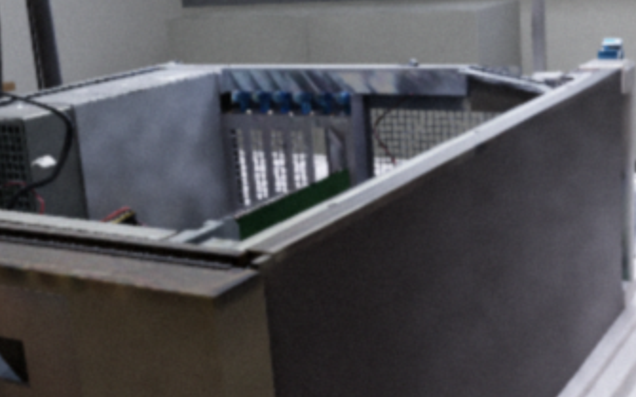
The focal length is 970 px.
Which sits in front relative to the camera, the point at (171, 198) or the point at (187, 299)? -> The point at (187, 299).
Roughly how far is the point at (355, 371) from the point at (187, 299) in the actual scene? -> 96 mm.
Would you say the point at (86, 133) or the point at (395, 261) is farther from the camera? -> The point at (86, 133).
Depth of the point at (365, 253) from the viewer? -> 360 mm.
Let me know the depth of the point at (355, 371). -> 361 mm.
I'm wondering how far the point at (365, 253) is from the point at (171, 198). -> 443 mm.
